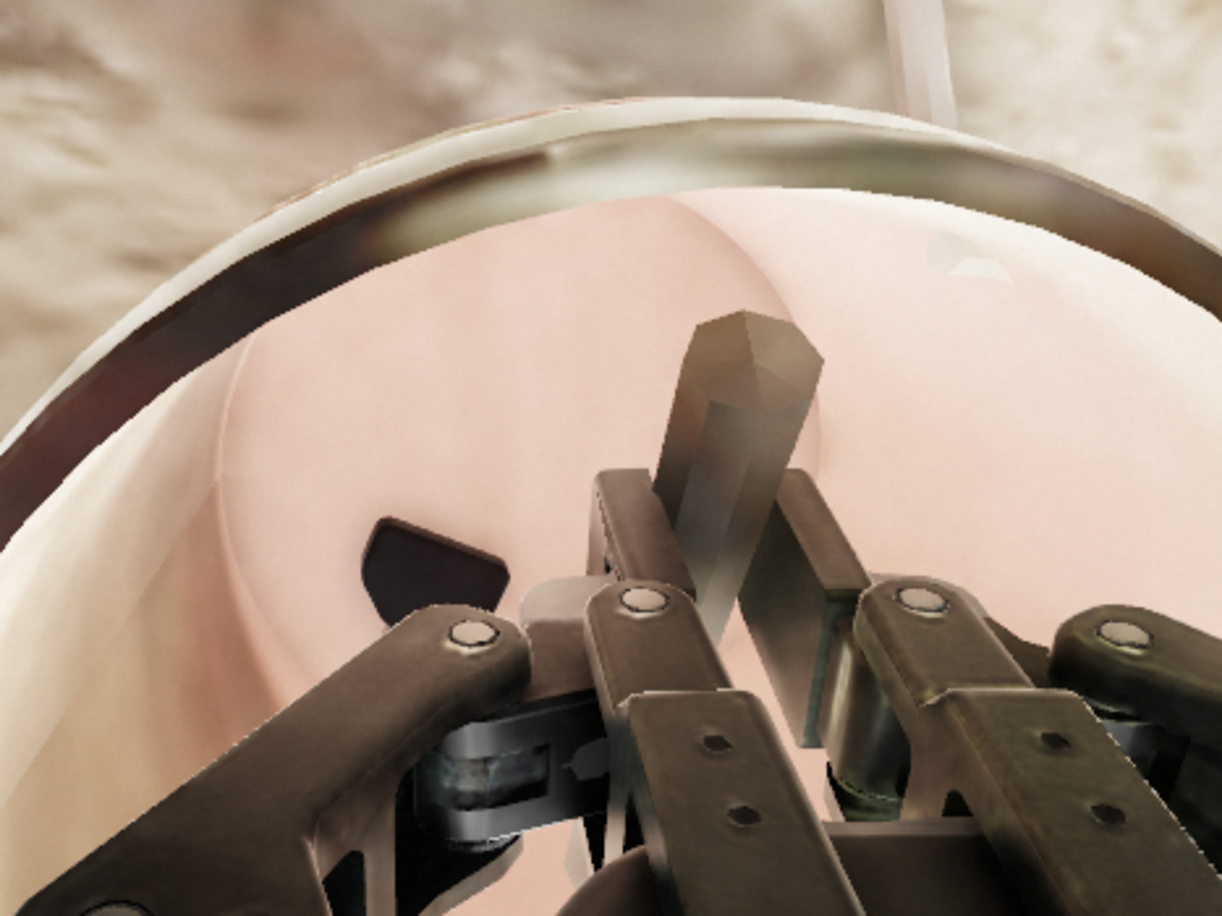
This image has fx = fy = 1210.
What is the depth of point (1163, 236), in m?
0.120
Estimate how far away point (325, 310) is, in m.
0.304
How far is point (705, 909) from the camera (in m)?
0.078
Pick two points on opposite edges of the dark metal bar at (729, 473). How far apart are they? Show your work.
True size: about 1.5 cm
Endpoints: (662, 448), (776, 491)
Apparent size = sqrt((776 - 662)^2 + (491 - 448)^2) = 122 px
